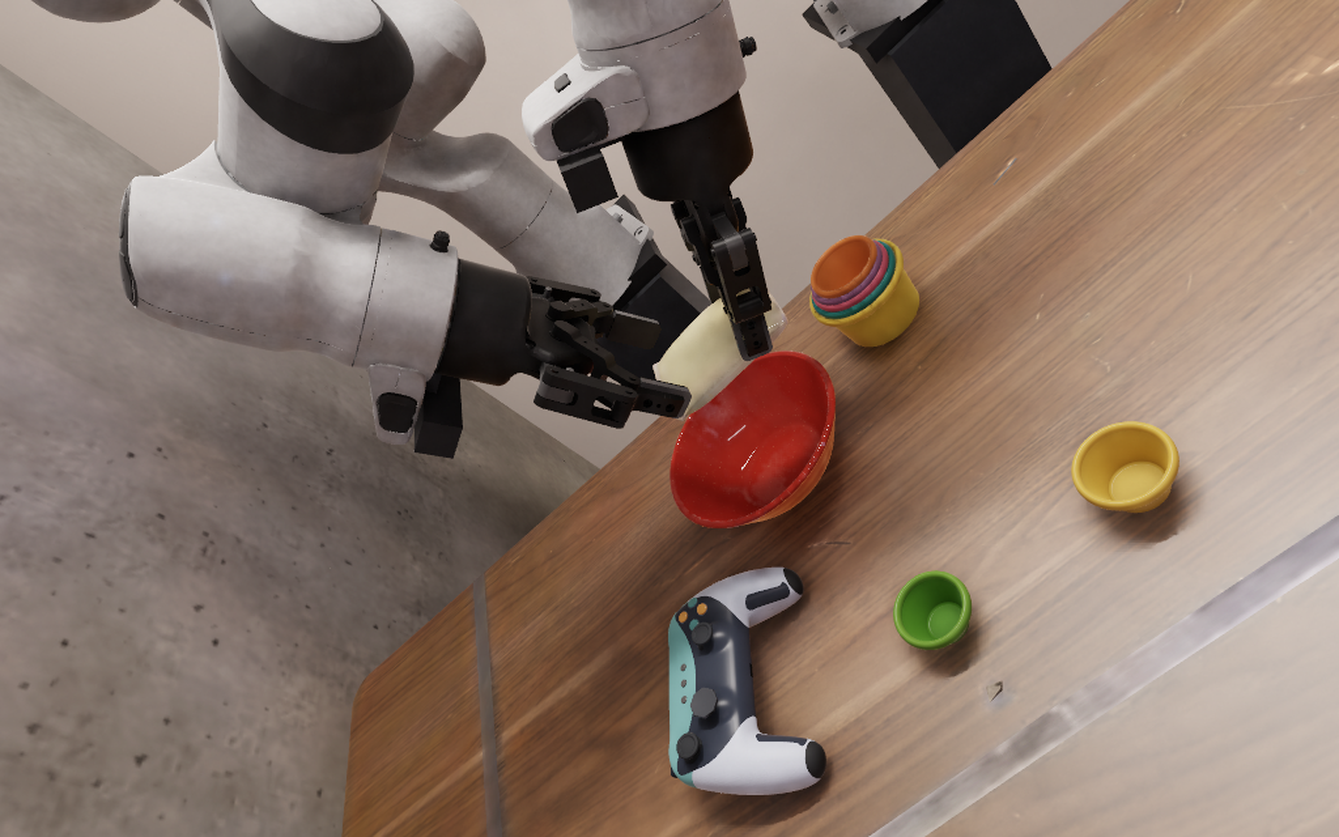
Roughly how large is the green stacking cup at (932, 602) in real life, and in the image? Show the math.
Physical span ≈ 5.0 cm
Edge pixels: (932, 571), (932, 649)
Apparent span = 649 - 571 = 78 px
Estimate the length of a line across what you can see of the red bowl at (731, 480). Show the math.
Physical span ≈ 15.9 cm
Edge pixels: (681, 512), (832, 383)
Apparent span = √((832 - 681)² + (512 - 383)²) = 199 px
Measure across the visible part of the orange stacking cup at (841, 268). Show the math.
Physical span ≈ 6.1 cm
Edge pixels: (816, 294), (870, 239)
Apparent span = √((870 - 816)² + (294 - 239)²) = 77 px
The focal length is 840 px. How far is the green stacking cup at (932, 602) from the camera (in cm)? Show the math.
Depth = focal length × physical span / apparent span = 840 × 5.0 / 78 = 53.8 cm
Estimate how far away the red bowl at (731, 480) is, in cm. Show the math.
Depth = focal length × physical span / apparent span = 840 × 15.9 / 199 = 67.1 cm
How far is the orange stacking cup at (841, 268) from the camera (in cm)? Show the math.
Depth = focal length × physical span / apparent span = 840 × 6.1 / 77 = 66.5 cm
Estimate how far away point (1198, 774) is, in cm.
40.5
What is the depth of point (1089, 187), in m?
0.644
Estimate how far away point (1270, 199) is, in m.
0.538
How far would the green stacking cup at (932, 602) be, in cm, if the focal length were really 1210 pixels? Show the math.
Depth = focal length × physical span / apparent span = 1210 × 5.0 / 78 = 77.6 cm
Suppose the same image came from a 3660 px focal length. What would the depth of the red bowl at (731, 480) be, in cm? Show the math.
Depth = focal length × physical span / apparent span = 3660 × 15.9 / 199 = 292.4 cm
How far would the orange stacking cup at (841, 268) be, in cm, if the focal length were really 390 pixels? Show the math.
Depth = focal length × physical span / apparent span = 390 × 6.1 / 77 = 30.9 cm
